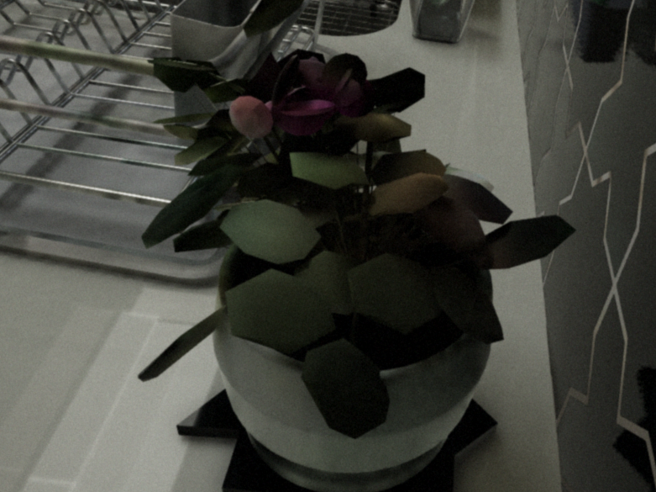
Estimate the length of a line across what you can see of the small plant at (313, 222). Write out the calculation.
Physical size ≈ 15.3 cm
Edge pixels: (221, 375), (409, 67)
Size in pixels = √((409 - 221)² + (375 - 67)²) = 361 px
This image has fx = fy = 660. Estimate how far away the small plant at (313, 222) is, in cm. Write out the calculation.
Distance = focal length · physical size / size in pixels = 660 · 15.3 / 361 = 28.0 cm
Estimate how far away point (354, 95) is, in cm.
23.2
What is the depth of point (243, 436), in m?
0.322
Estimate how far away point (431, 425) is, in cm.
26.5
